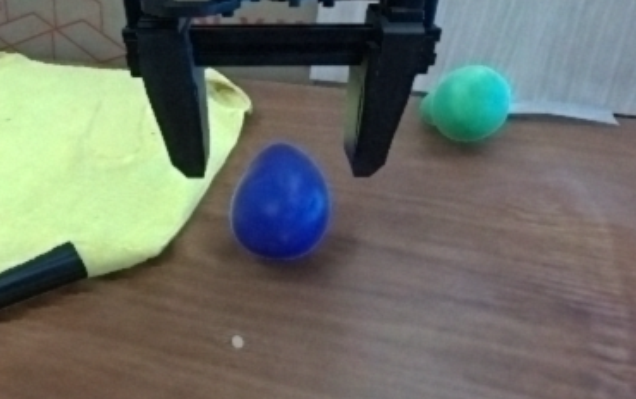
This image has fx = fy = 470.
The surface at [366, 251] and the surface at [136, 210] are 0.11 m apart.
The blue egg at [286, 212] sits 0.16 m from the camera.
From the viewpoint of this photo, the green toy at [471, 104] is 0.27 m away.
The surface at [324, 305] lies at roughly 0.17 m from the camera.
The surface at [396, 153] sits 0.28 m from the camera.
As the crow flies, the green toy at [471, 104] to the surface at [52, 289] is 0.22 m.
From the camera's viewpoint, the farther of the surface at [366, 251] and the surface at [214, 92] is the surface at [214, 92].
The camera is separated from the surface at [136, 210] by 0.21 m.
